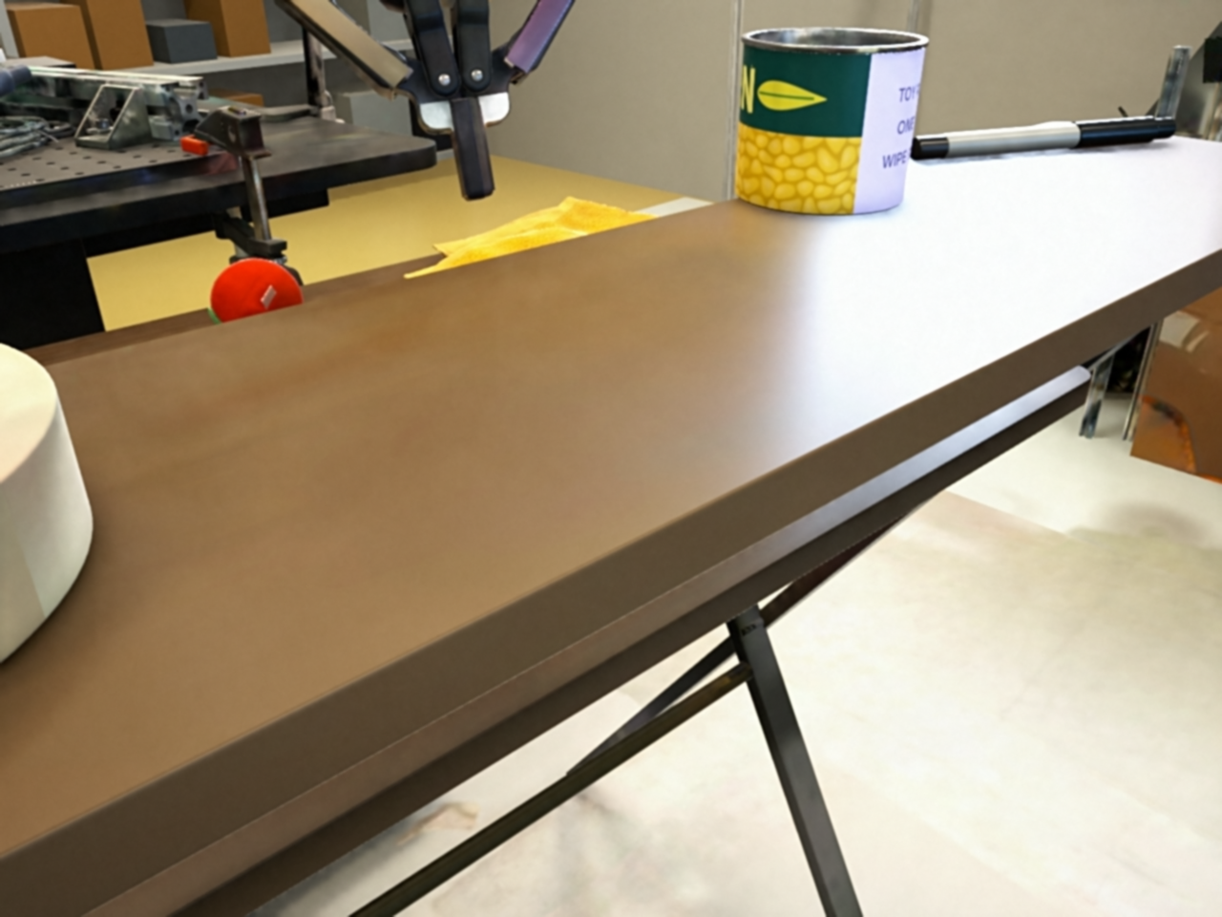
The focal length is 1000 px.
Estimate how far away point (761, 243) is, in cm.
32.8
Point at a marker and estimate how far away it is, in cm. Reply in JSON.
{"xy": [1042, 138], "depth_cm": 44.5}
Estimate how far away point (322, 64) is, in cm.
93.4
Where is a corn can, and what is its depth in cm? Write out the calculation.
Position in the image: (801, 120)
Endpoints: (739, 118), (913, 125)
Apparent span = √((913 − 739)² + (125 − 118)²) = 174 px
Actual span ≈ 6.2 cm
Distance from the camera = focal length × actual span / apparent span = 1000 × 6.2 / 174 = 35.6 cm
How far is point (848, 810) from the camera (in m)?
1.178
